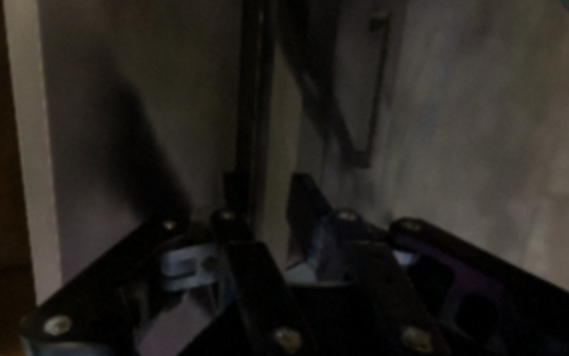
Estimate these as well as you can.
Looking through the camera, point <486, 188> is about 818 millimeters away.
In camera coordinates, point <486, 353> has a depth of 90 millimeters.
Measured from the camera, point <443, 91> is 844 millimeters away.
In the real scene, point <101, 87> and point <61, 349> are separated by 87 millimeters, point to point.
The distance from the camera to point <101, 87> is 125 millimeters.
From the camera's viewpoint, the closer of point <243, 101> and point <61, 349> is point <61, 349>.
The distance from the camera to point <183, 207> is 164 millimeters.
